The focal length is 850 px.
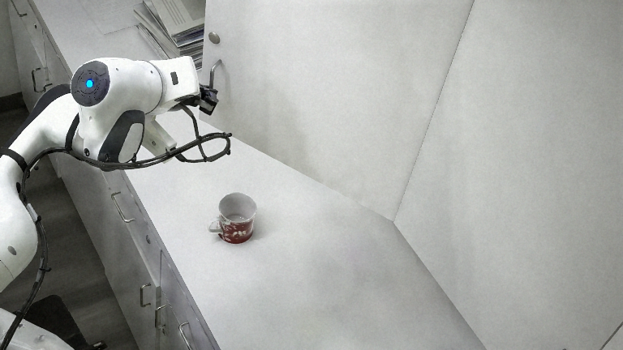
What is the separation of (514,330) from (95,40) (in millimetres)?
1623

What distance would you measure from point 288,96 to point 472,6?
42.8 cm

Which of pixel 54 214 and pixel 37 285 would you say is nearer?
pixel 37 285

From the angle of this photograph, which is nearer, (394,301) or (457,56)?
(457,56)

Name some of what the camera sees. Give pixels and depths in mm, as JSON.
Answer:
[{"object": "red mug", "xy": [234, 211], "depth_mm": 2135}, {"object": "counter drawer", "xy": [143, 231], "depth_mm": 2218}]

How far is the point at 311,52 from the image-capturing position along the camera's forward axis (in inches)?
56.28

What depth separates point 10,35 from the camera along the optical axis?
311.4 cm

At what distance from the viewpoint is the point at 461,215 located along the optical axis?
1.397m

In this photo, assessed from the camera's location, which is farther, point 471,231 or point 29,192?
point 29,192

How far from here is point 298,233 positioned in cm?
215.0

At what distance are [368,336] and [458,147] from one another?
776 millimetres

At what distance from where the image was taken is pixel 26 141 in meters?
1.320

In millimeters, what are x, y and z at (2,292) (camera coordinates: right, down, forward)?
(-1052, 401, 2881)

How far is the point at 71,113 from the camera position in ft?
4.354

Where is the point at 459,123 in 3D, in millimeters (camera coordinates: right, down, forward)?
(231, -80, 1323)

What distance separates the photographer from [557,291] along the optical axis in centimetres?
123.8

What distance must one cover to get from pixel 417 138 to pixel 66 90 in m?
0.581

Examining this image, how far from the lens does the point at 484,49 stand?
1.217 metres
